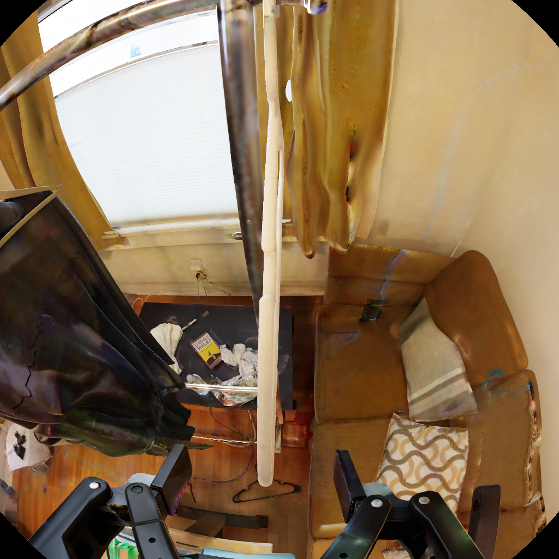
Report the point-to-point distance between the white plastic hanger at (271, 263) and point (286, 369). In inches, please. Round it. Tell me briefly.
The distance is about 43 inches.
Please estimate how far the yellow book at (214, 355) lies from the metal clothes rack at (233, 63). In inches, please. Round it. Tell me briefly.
Straight line: 47 inches.
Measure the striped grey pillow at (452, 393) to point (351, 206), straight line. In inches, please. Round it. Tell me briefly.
It comes to 35 inches.
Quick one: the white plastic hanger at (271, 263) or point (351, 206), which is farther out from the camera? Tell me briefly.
My answer is point (351, 206).
